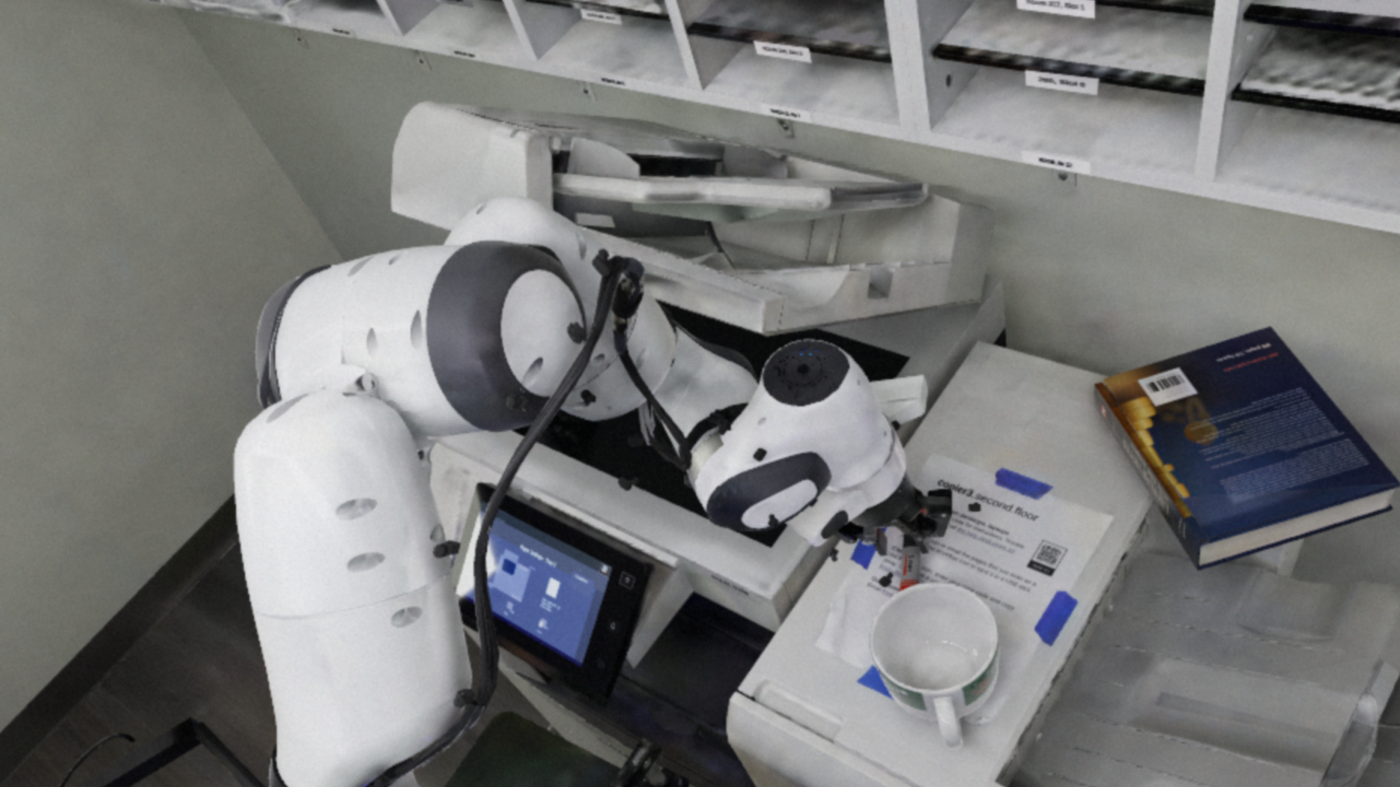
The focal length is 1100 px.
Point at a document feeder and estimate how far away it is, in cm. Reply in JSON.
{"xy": [781, 262], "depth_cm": 134.9}
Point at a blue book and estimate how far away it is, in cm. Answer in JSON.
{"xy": [1182, 431], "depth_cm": 115.0}
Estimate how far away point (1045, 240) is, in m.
1.43
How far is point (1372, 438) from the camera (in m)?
1.35
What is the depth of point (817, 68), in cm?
109.6
